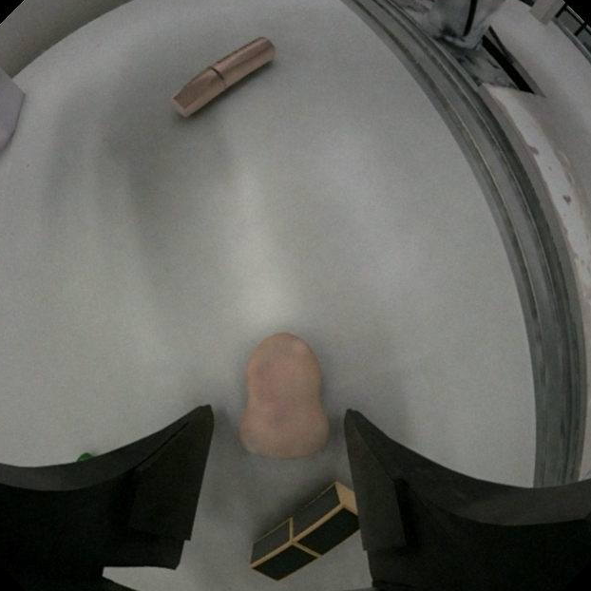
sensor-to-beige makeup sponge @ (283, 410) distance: 10.0 centimetres
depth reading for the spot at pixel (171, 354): 13.3 centimetres
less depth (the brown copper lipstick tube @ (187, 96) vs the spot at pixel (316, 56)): the brown copper lipstick tube @ (187, 96)
